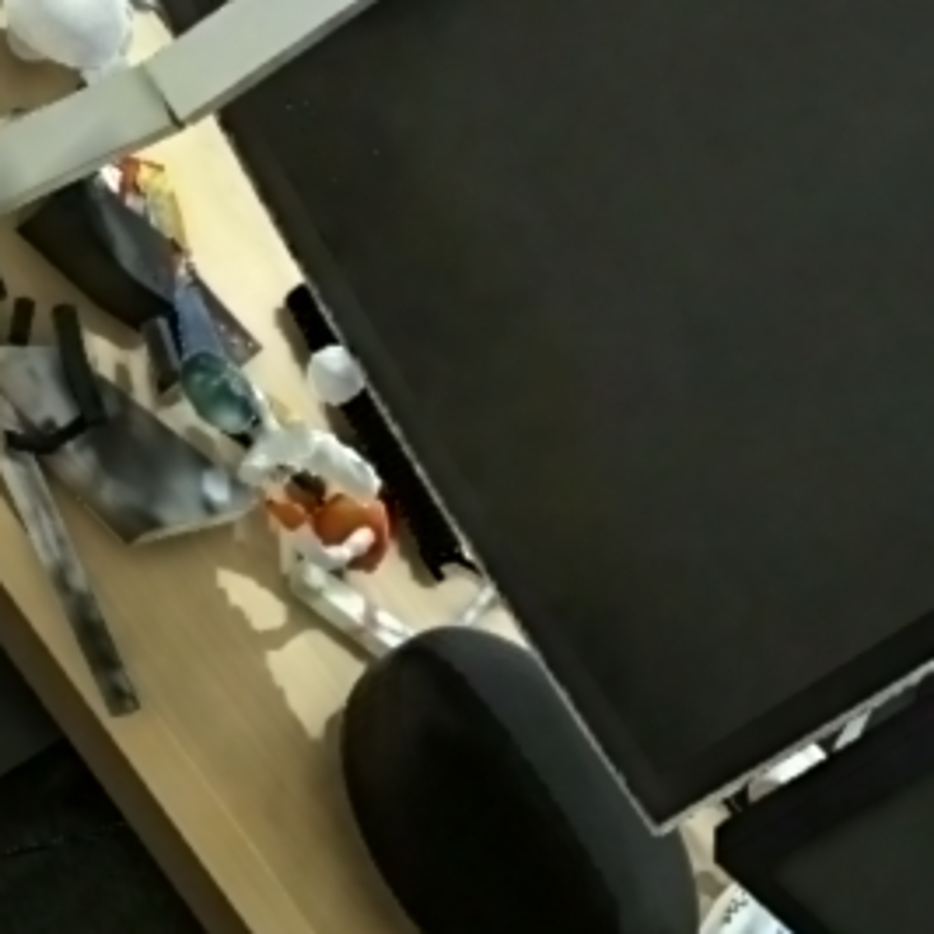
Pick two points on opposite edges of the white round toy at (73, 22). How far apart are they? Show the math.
True size: about 5.7 cm
Endpoints: (6, 22), (129, 22)
Size in the image = 129 - 6 = 123 px
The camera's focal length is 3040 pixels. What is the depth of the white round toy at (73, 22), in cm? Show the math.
Distance from the camera = focal length * true size / size in the image = 3040 * 5.7 / 123 = 140.9 cm
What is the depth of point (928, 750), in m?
1.186
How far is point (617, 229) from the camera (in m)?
1.205
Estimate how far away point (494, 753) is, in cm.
125.6
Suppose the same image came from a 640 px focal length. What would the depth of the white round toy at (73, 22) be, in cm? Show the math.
Distance from the camera = focal length * true size / size in the image = 640 * 5.7 / 123 = 29.7 cm
